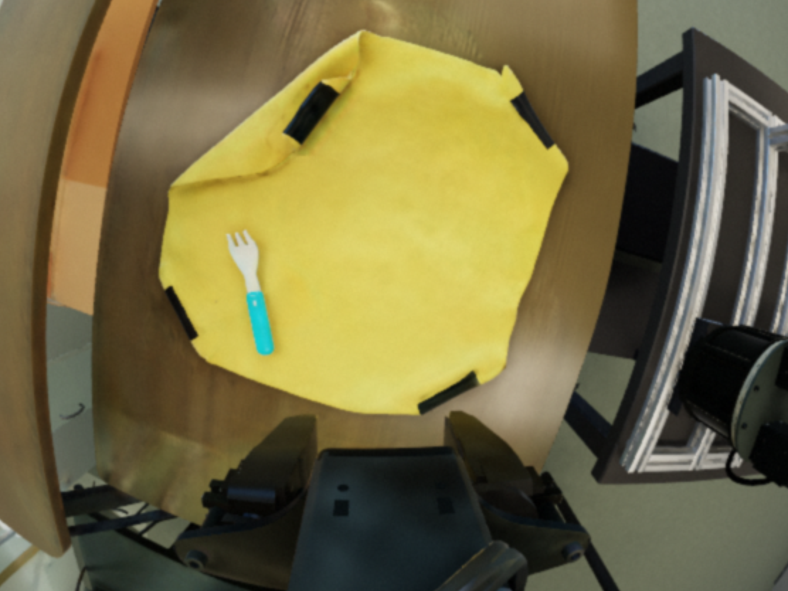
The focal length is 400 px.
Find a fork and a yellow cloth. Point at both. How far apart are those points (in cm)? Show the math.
Fork: pixel (254, 302), depth: about 29.6 cm
Yellow cloth: pixel (411, 146), depth: about 29.2 cm
Gap across the image: about 16.6 cm
Depth gap = 29.6 - 29.2 = 0.4 cm
Distance = sqrt(gap across the image^2 + depth gap^2) = sqrt(16.6^2 + 0.4^2) = 16.6 cm
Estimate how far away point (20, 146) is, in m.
0.180
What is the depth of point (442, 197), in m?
0.294
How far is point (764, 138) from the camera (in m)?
0.259
